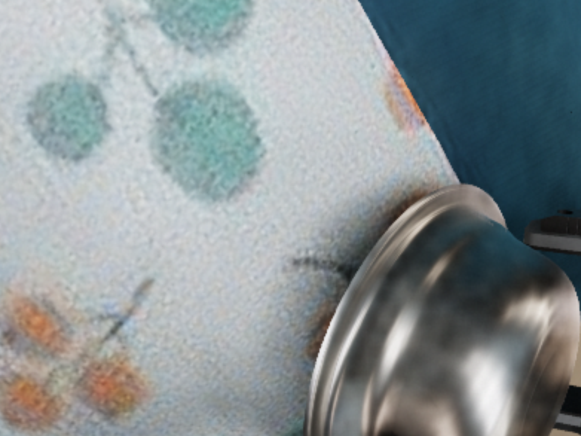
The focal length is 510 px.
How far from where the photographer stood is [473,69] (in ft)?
0.60

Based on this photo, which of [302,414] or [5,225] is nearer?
[5,225]

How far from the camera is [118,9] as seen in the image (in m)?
0.12

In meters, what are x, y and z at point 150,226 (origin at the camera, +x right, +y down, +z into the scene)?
(-0.039, 0.003, 0.137)

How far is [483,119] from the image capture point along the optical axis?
0.625 ft

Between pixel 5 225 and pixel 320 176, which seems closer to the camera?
pixel 5 225

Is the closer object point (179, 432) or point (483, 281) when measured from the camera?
point (483, 281)

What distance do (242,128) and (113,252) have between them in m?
0.05

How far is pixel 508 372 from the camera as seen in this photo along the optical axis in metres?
0.12

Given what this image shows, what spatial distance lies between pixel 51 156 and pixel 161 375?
0.07 metres

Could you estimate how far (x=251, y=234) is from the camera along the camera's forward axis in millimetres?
152

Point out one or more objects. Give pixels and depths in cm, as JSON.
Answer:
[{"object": "steel bowl", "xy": [474, 313], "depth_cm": 12.9}]

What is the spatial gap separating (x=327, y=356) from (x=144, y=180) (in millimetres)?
67

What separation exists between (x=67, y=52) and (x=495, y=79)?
0.16 metres

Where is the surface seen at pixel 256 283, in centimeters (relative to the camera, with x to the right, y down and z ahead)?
(-1.1, 2.0, 15.6)

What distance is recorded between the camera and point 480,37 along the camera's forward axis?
181 millimetres

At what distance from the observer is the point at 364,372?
0.13 metres

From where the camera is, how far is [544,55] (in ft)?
0.66
